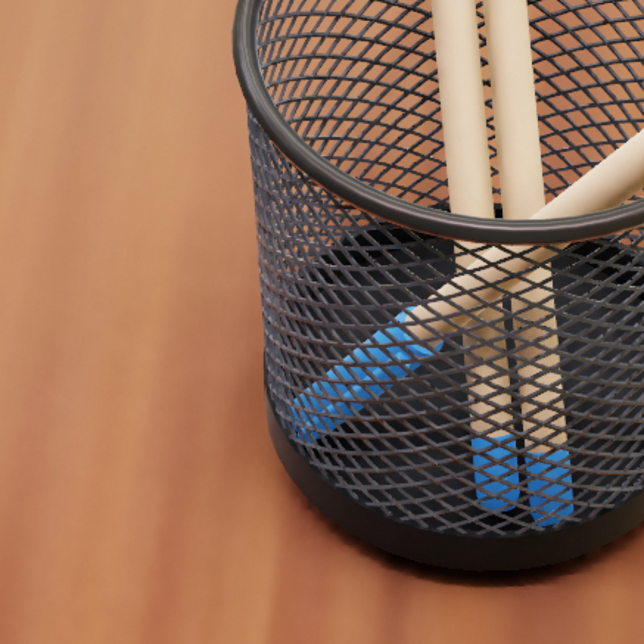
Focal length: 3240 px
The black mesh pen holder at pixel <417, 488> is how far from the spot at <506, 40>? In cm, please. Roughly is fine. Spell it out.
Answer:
nine centimetres
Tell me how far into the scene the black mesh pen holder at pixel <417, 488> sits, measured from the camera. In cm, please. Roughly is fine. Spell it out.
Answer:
sixty centimetres
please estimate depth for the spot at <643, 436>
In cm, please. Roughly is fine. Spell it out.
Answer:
fifty-seven centimetres
